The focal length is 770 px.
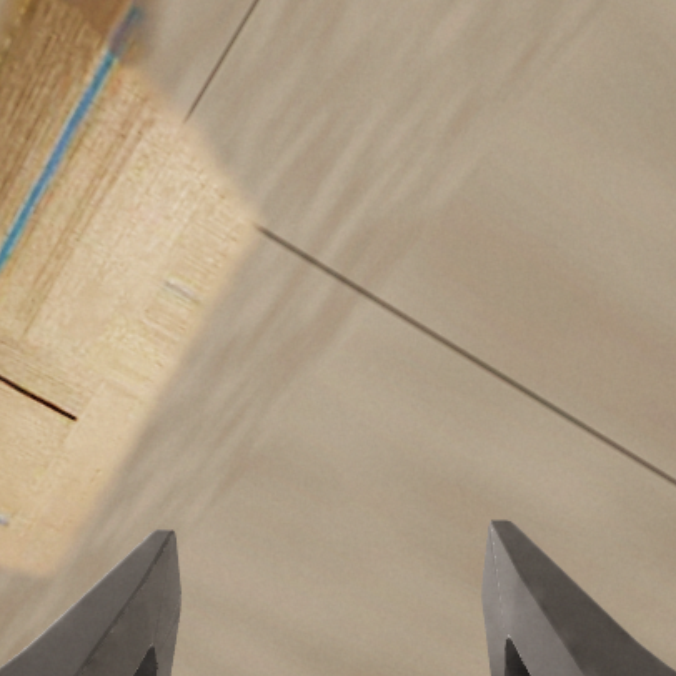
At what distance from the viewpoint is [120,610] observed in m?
0.085

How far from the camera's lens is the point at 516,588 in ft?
0.301

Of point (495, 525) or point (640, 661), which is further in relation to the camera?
point (495, 525)

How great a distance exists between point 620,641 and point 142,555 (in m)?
0.056

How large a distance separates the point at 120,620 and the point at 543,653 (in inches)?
1.74

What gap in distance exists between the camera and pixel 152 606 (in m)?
0.097

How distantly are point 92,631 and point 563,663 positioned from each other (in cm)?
4.7

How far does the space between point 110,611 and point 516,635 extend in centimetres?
4.6

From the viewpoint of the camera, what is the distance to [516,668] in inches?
3.88

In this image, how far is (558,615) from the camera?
0.081 meters

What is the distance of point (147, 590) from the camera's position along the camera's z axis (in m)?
0.094

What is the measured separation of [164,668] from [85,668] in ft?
0.106

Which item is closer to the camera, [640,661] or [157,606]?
[640,661]

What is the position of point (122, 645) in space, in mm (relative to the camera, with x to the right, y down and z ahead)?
(-23, 33, 86)

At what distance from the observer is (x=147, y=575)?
9.4 cm

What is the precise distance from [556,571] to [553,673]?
0.045ft

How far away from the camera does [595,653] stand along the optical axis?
74mm

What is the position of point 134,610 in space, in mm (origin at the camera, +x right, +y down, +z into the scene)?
(-23, 31, 89)

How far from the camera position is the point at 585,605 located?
0.083m

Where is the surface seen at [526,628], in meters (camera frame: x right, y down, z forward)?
(0.021, 0.032, 0.088)
